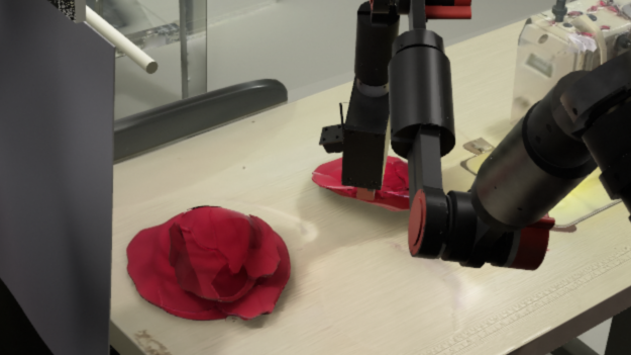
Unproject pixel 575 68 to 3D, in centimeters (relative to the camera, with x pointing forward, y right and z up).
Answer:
(162.5, 30.4, 12.7)

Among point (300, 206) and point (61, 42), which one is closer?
point (61, 42)

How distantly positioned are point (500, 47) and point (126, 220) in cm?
69.1

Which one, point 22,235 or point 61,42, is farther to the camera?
point 22,235

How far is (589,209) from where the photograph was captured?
5.631 ft

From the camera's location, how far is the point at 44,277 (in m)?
1.293

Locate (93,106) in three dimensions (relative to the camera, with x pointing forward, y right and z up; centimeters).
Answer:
(108.8, -17.2, 5.5)

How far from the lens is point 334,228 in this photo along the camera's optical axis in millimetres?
1655

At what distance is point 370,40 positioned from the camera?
4.638ft

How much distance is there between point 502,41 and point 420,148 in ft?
2.831

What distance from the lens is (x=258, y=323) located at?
1.502 m

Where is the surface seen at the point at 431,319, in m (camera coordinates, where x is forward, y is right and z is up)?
(1.524, 0.127, -0.154)

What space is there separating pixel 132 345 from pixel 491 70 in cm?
76.6

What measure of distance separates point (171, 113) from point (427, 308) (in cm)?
47.5

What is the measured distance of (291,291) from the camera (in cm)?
155.0

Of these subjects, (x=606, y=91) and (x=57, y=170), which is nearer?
(x=606, y=91)

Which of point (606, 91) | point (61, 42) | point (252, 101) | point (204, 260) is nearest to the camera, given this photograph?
point (606, 91)

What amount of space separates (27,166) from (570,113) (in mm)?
522

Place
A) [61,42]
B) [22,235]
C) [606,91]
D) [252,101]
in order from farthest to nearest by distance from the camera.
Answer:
[252,101] → [22,235] → [61,42] → [606,91]

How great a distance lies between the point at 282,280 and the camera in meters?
1.535

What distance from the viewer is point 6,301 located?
1802 mm

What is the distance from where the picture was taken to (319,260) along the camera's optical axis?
5.252ft

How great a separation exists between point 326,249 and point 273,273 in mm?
124
